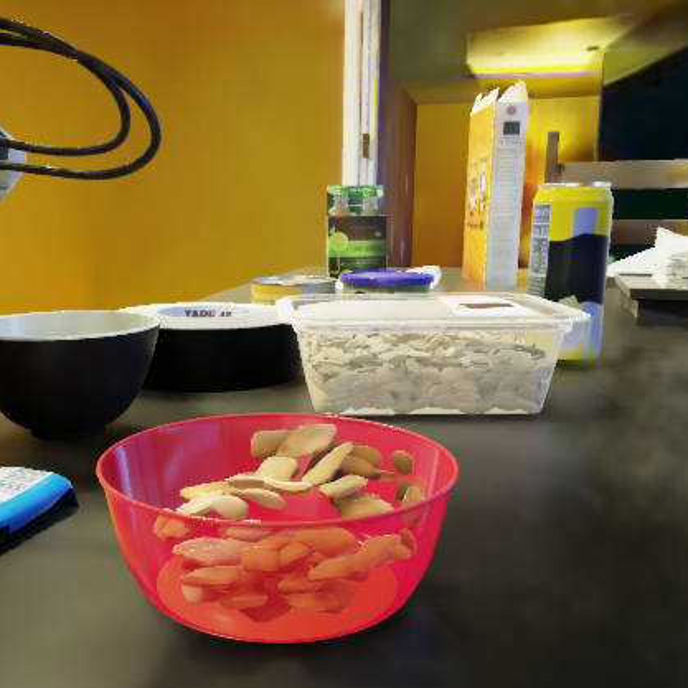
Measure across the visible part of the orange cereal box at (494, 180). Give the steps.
Physical size: about 29.3 cm
Edges: (487, 286), (500, 97)
Size in the image = sqrt((500 - 487)^2 + (286 - 97)^2) = 189 px
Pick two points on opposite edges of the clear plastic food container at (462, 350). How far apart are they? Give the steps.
Physical size: about 15.7 cm
Edges: (300, 353), (558, 353)
Size in the image = 558 - 300 = 258 px
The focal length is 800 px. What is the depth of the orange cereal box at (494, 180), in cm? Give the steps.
Distance from the camera = focal length * physical size / size in the image = 800 * 29.3 / 189 = 124.0 cm
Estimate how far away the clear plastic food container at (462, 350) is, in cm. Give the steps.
Distance from the camera = focal length * physical size / size in the image = 800 * 15.7 / 258 = 48.7 cm
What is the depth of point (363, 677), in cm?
22.6
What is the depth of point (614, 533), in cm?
32.2
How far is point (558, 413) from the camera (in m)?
0.510
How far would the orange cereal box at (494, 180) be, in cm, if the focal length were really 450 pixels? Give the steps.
Distance from the camera = focal length * physical size / size in the image = 450 * 29.3 / 189 = 69.8 cm
